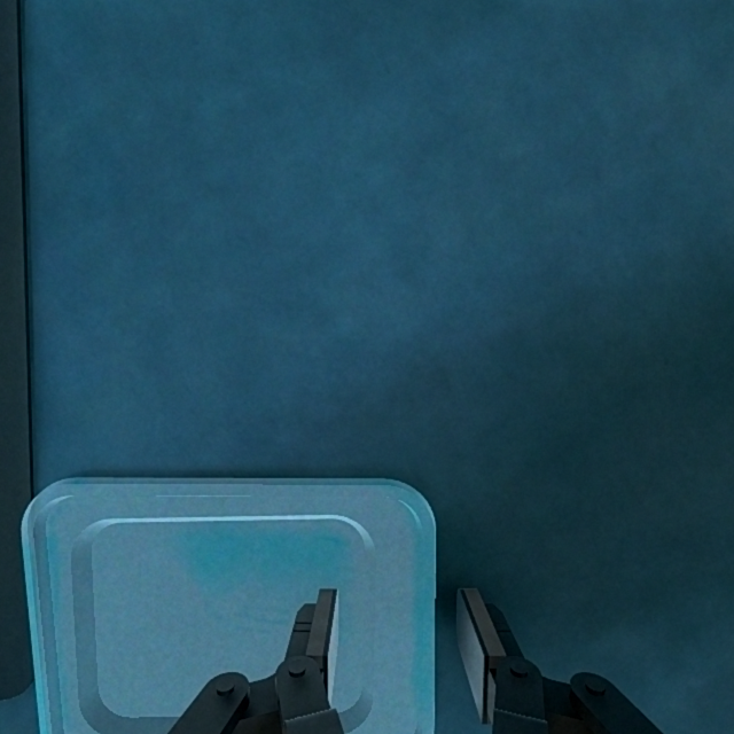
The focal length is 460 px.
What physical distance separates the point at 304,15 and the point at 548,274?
0.120 m

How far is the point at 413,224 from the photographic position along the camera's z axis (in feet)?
0.530

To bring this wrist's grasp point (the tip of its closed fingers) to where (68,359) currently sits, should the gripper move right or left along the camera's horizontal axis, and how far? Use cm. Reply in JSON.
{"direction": "left", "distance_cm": 11.8}

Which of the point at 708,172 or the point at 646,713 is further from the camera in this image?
the point at 646,713

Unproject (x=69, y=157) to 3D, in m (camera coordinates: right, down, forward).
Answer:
(-0.102, -0.071, 0.159)

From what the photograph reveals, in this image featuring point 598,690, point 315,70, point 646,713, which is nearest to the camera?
point 598,690

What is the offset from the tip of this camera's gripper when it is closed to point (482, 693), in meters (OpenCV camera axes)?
(0.023, 0.005, -0.032)

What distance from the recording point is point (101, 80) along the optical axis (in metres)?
0.156

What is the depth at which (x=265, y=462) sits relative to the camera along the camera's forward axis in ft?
0.561

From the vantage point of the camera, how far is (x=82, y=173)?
0.159 metres

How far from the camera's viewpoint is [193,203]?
16.1 cm

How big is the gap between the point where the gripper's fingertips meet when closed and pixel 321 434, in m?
0.073

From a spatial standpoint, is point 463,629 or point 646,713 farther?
point 646,713

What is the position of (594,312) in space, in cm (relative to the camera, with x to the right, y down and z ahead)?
(8.1, -1.9, 16.5)

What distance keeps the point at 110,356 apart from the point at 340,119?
0.378ft

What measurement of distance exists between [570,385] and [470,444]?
42 mm

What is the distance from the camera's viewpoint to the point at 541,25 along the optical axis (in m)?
0.155

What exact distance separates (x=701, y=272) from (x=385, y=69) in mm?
130

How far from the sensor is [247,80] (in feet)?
0.512

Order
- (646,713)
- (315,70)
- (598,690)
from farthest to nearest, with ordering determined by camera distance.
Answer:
(646,713) > (315,70) > (598,690)

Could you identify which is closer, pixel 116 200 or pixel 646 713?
pixel 116 200

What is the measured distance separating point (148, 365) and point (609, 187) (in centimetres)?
17.3

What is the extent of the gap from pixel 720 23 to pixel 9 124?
0.784 feet

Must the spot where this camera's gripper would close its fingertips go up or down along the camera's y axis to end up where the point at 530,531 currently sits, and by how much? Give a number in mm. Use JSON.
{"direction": "up", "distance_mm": 31}

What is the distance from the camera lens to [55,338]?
0.543 ft

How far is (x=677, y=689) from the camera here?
0.596ft

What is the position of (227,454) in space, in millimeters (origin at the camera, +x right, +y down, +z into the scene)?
(-51, 32, 171)
